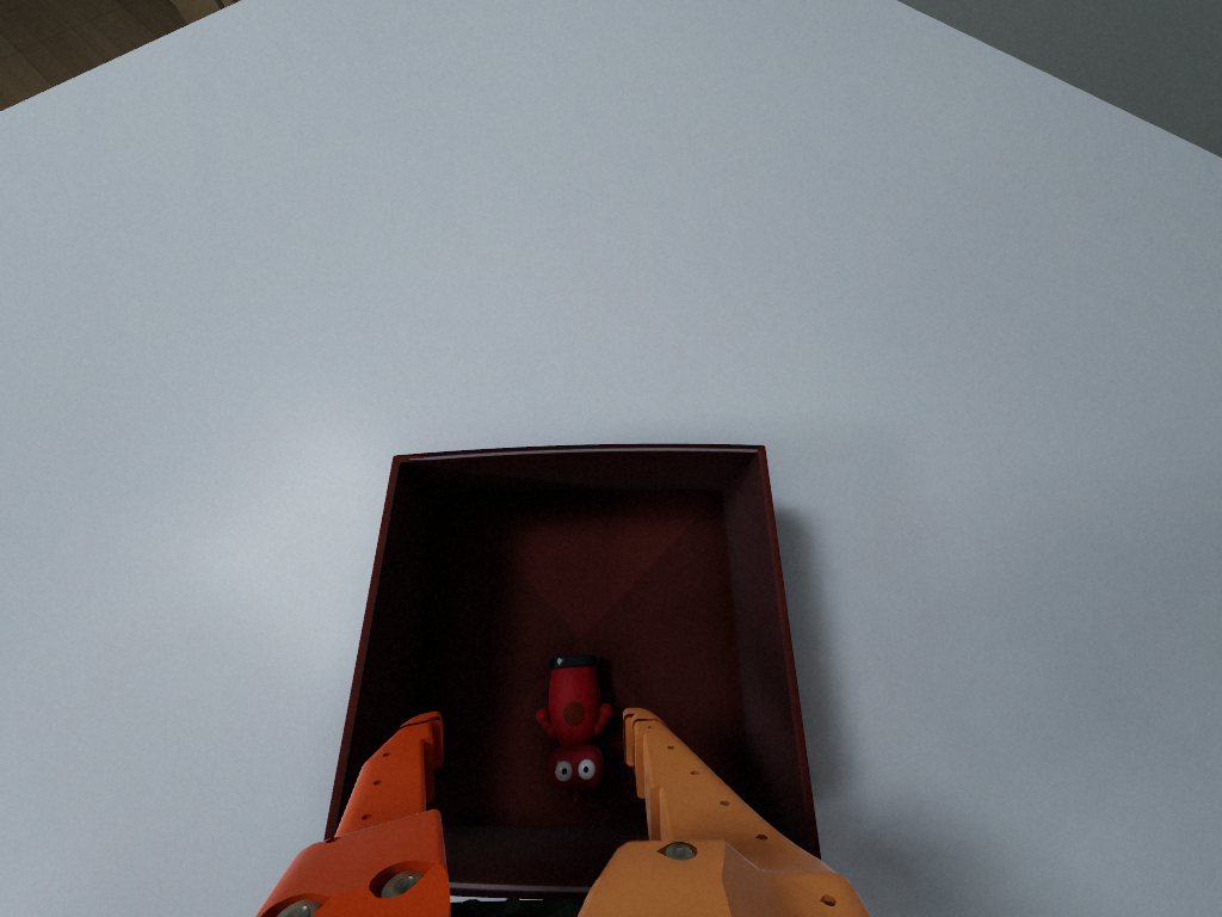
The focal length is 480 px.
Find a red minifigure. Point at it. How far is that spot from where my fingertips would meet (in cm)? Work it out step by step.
Where the fingertips would meet: at (573, 719), depth: about 12.6 cm
Red minifigure: at (576, 707), depth: about 15.7 cm
Ahead = object depth - fingertip depth = 15.7 - 12.6 = 3.1 cm
Right of the fingertips: about -0.1 cm
Down from the fingertips: about 1.3 cm
Distance = sqrt(ahead^2 + right^2 + down^2) = sqrt(3.1^2 + (-0.1)^2 + 1.3^2) = 3.4 cm
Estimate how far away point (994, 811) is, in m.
0.16
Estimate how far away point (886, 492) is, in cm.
20.2
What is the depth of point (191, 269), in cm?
24.0
